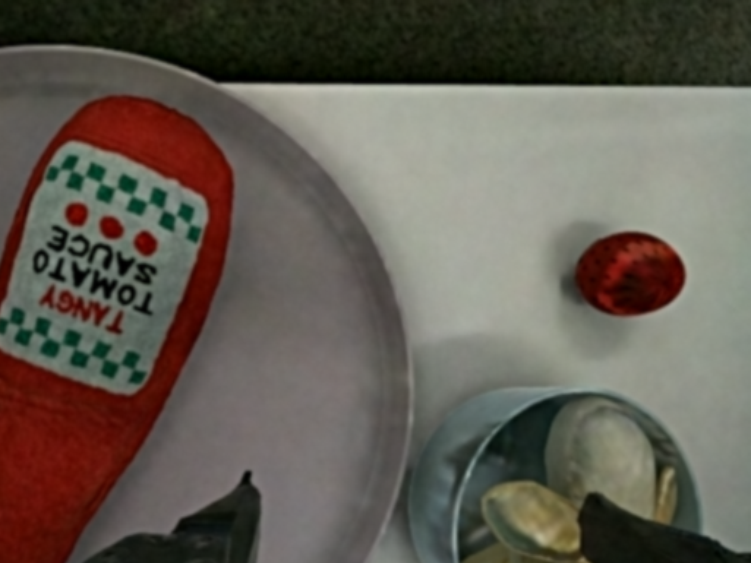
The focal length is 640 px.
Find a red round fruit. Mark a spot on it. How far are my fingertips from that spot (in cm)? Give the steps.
Where the fingertips would meet: at (410, 496), depth ≈ 18.7 cm
Red round fruit: at (627, 268), depth ≈ 28.2 cm
Forward = object depth - fingertip depth = 28.2 - 18.7 = 9.5 cm
Right of the fingertips ≈ 11.3 cm
Down from the fingertips ≈ -7.4 cm
Distance = sqrt(forward^2 + right^2 + down^2) = sqrt(9.5^2 + 11.3^2 + (-7.4)^2) = 16.5 cm
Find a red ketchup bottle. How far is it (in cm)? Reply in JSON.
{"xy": [44, 363], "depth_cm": 19.5}
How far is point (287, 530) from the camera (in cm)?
27.5
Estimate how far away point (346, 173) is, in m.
0.295
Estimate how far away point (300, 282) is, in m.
0.283
